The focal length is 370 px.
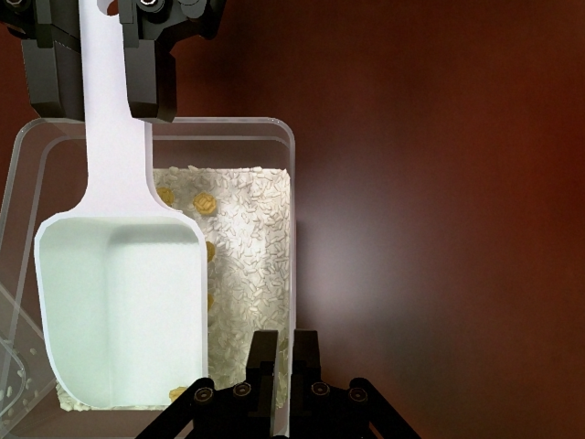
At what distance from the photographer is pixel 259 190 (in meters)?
0.171

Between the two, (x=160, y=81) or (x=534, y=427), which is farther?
(x=534, y=427)

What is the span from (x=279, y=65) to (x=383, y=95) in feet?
0.272

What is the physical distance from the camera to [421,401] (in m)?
0.225

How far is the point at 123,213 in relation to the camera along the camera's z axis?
11.3 cm

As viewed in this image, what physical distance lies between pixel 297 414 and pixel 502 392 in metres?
0.196

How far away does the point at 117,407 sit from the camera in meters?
0.151

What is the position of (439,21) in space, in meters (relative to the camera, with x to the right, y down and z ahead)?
(0.117, -0.158, 0.291)

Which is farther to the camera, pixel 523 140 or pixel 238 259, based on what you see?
pixel 523 140

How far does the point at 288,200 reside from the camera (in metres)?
0.168

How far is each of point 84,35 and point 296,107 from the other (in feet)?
0.590

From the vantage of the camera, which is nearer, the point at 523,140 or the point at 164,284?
the point at 164,284

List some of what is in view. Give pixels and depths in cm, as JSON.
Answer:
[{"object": "white plastic scoop", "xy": [116, 320], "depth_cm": 14.4}]

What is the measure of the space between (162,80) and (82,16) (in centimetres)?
3.4

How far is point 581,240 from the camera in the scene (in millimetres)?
247

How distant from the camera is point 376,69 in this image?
281 millimetres

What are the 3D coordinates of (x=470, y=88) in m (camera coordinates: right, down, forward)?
(0.135, -0.099, 0.276)

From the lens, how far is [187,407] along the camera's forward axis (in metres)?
0.094
